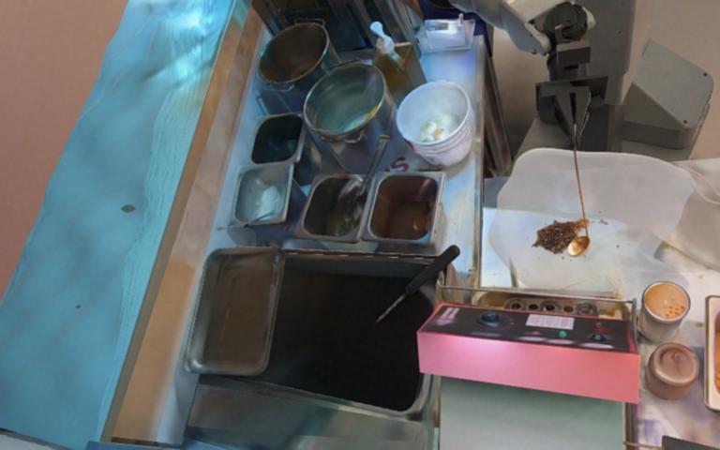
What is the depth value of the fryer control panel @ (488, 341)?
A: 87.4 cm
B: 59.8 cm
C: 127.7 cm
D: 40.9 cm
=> B
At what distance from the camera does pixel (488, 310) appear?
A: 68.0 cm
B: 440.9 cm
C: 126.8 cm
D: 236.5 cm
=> A
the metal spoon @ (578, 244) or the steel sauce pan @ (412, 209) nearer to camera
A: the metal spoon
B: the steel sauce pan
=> A
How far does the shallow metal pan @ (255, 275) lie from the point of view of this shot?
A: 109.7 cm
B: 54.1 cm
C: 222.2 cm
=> A
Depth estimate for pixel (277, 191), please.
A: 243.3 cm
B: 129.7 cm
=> B
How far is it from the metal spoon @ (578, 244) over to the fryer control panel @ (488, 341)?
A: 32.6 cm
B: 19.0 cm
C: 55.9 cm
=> A
